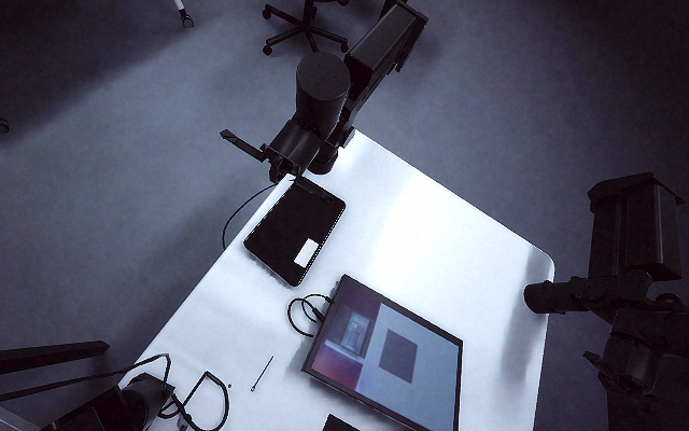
Question: Depth reading at the display at 365,323?
Answer: The depth is 0.456m.

Question: Going by depth from the camera, is pixel 635,275 the nearer one relative to pixel 345,80? Answer yes or no.
Answer: No.

Question: Where along the depth axis is pixel 385,212, counting from the camera?
Answer: Estimated at 0.582m.

Question: Depth-wise, which is further back, pixel 641,335 or pixel 345,83?
Answer: Pixel 641,335 is the more distant one.

Question: Please tell me the depth of pixel 426,231 as seen from the camera.
Answer: That's 0.595m.

Question: What's the range from the camera to pixel 592,301?
Answer: Roughly 0.465m.

